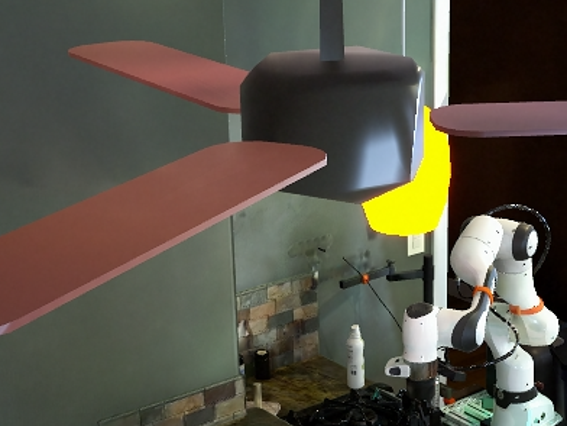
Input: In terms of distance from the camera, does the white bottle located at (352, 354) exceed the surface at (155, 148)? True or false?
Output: True.
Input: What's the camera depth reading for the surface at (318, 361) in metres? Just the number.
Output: 4.15
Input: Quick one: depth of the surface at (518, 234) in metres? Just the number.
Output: 3.40
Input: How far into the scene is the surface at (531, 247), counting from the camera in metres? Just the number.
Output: 3.42
